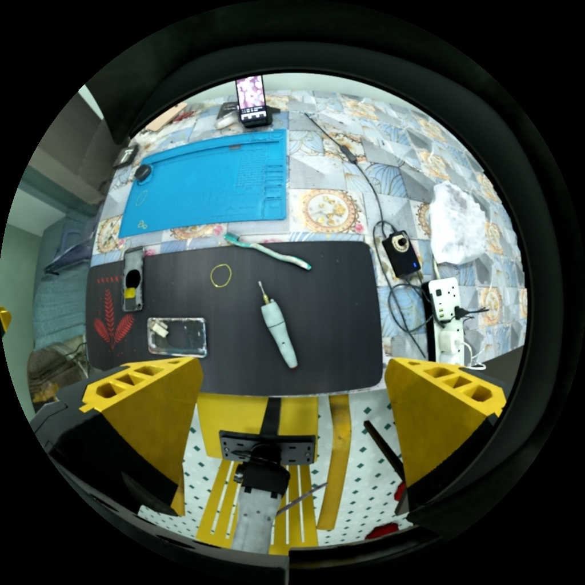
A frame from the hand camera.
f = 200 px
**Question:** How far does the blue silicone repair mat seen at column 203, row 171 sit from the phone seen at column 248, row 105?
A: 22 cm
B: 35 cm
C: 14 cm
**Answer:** A: 22 cm

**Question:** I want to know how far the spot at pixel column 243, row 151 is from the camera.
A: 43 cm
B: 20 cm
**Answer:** A: 43 cm

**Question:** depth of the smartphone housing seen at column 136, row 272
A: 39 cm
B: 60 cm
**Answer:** A: 39 cm

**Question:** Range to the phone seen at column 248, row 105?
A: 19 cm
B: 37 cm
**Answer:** B: 37 cm

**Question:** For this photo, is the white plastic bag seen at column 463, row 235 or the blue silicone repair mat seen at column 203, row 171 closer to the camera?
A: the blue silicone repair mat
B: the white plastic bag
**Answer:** B: the white plastic bag

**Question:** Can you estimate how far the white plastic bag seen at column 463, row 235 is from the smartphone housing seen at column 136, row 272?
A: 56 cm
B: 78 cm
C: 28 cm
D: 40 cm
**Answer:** B: 78 cm

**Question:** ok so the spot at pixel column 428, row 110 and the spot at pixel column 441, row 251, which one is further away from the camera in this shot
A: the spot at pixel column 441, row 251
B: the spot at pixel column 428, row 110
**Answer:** A: the spot at pixel column 441, row 251

